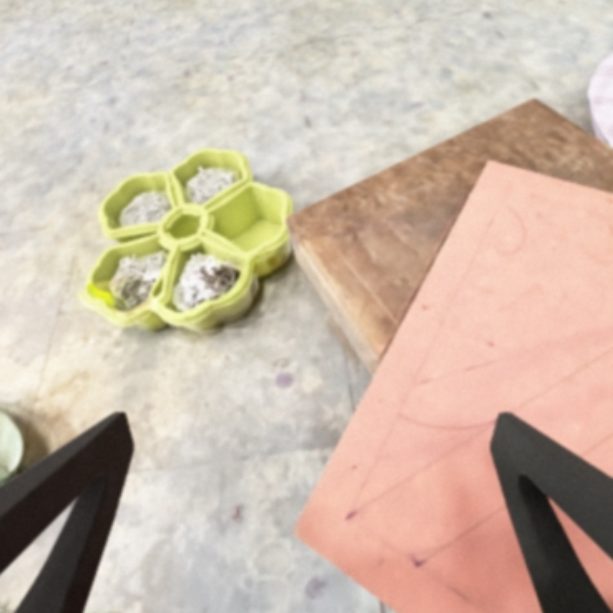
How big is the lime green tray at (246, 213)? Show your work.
True span ≈ 20.5 cm
Opposite edges: (103, 232), (290, 246)
Apparent span = √((290 − 103)² + (246 − 232)²) = 188 px
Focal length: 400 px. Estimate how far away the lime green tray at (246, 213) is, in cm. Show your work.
Depth = focal length × true span ÷ apparent span = 400 × 20.5 ÷ 188 = 43.6 cm
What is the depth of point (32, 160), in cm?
61.5
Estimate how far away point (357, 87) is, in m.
0.598
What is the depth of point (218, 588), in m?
0.309
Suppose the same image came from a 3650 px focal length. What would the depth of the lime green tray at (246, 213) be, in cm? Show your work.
Depth = focal length × true span ÷ apparent span = 3650 × 20.5 ÷ 188 = 398.0 cm
